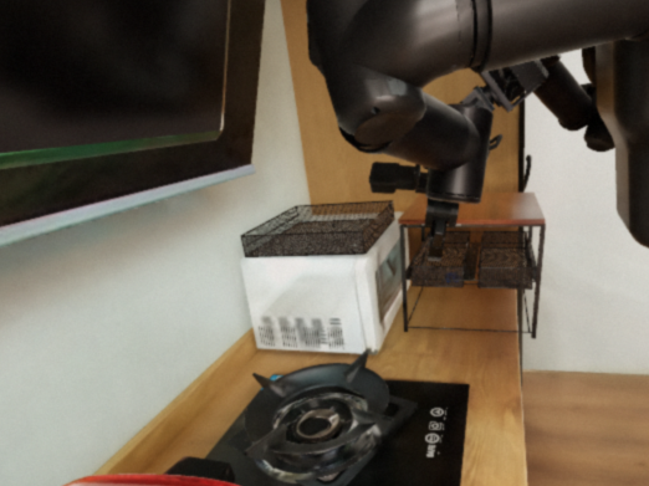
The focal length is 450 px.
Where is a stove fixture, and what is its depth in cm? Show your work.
Location: (349, 373)
Edges: (268, 464), (367, 355)
Size in the image = √((367 − 268)² + (464 − 355)²) = 147 px
True size ≈ 26.0 cm
Depth = focal length × true size ÷ size in the image = 450 × 26.0 ÷ 147 = 79.6 cm
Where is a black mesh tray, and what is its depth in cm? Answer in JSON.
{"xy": [302, 239], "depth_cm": 92.8}
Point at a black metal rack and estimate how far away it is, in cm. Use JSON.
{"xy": [536, 279], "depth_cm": 94.3}
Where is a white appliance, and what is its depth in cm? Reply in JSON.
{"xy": [292, 311], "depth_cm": 97.4}
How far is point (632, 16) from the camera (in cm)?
33.7
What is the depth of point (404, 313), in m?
1.045
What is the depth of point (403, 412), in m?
0.764
